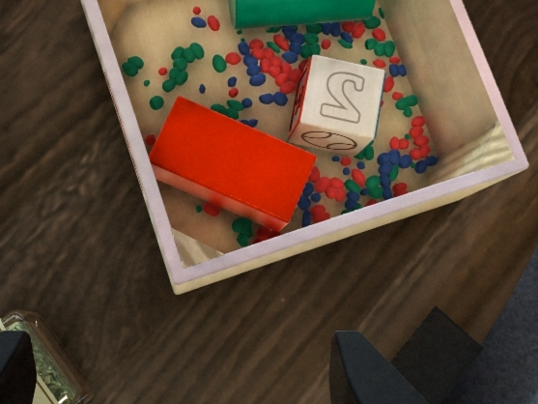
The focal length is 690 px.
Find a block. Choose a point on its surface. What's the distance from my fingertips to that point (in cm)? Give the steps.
Where the fingertips would meet: at (182, 357), depth ≈ 10.9 cm
Block: at (354, 99), depth ≈ 27.2 cm
Ahead = object depth - fingertip depth = 27.2 - 10.9 = 16.3 cm
Right of the fingertips ≈ 5.6 cm
Down from the fingertips ≈ -6.6 cm
Straight-line distance = √(ahead² + right² + down²) = √(16.3² + 5.6² + (-6.6)²) = 18.5 cm
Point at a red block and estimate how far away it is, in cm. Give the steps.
Pixel: (198, 141)
Edge pixels: (159, 133), (300, 195)
Span in the image = √((300 - 159)² + (195 - 133)²) = 154 px
Actual span ≈ 5.9 cm
Distance = focal length · actual span / span in the image = 690 · 5.9 / 154 = 26.4 cm
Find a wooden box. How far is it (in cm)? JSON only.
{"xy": [411, 20], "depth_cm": 28.6}
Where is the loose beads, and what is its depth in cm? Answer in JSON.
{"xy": [296, 41], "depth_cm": 30.2}
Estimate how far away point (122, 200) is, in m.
0.293
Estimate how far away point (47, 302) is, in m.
0.283
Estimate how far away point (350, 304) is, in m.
0.293
